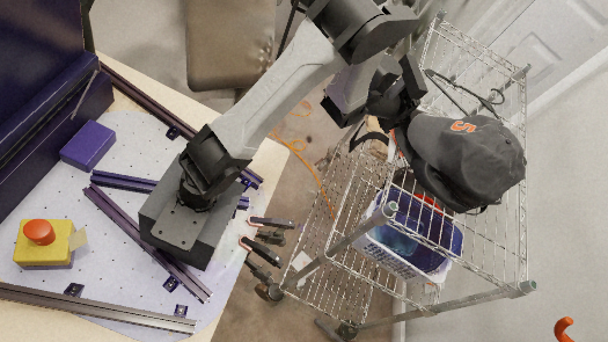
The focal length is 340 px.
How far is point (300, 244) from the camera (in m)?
1.774
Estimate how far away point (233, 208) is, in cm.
62.4
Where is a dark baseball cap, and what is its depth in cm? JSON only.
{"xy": [448, 182], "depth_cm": 77.7}
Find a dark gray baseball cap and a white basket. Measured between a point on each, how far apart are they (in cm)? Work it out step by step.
Dark gray baseball cap: at (481, 162), depth ≈ 71.8 cm
White basket: at (388, 266), depth ≈ 102.3 cm
Offset in the image plane ≈ 28.9 cm
Depth offset = 102.3 - 71.8 = 30.5 cm
Distance = sqrt(offset in the image plane^2 + depth offset^2) = sqrt(28.9^2 + 30.5^2) = 42.0 cm
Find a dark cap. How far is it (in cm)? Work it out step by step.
Position in the image: (419, 172)
Edges: (398, 146), (475, 215)
Apparent size = sqrt((475 - 398)^2 + (215 - 146)^2) = 103 px
Physical size ≈ 25.0 cm
Depth = focal length * physical size / apparent size = 340 * 25.0 / 103 = 82.5 cm
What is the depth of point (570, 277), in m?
1.021
